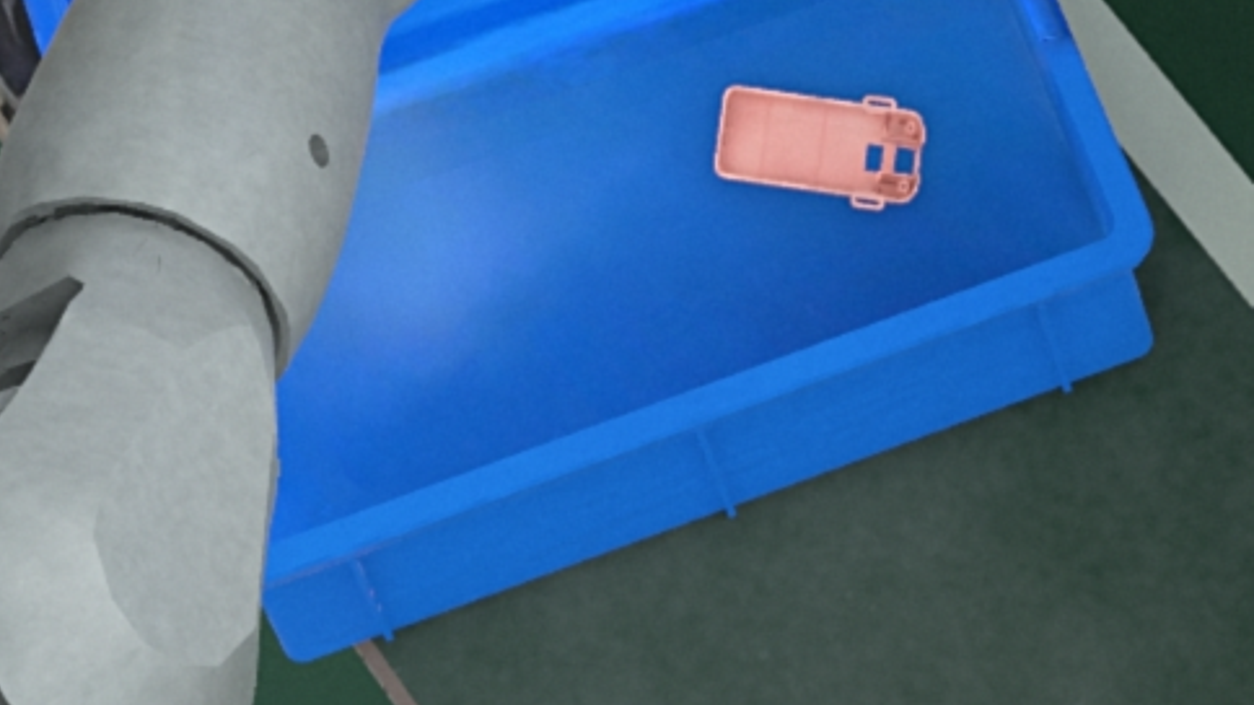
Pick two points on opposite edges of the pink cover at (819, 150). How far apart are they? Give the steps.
Physical size ≈ 4.1 cm
Endpoints: (814, 191), (826, 98)
Size in pixels = √((826 − 814)² + (191 − 98)²) = 94 px
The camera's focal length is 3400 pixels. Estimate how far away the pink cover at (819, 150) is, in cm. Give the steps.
Distance from the camera = focal length × physical size ÷ size in pixels = 3400 × 4.1 ÷ 94 = 148.3 cm
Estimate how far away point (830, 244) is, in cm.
148.6
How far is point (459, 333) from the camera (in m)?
1.478
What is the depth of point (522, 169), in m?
1.500
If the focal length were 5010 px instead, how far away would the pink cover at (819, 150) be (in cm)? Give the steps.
Distance from the camera = focal length × physical size ÷ size in pixels = 5010 × 4.1 ÷ 94 = 218.5 cm
